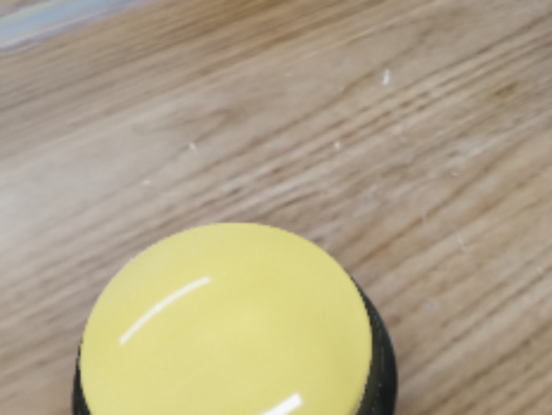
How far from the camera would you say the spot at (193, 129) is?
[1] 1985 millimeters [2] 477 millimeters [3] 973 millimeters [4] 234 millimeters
[4]
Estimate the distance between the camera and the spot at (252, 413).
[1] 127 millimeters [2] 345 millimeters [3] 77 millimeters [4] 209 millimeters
[1]
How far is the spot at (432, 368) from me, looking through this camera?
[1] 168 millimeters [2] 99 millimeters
[1]
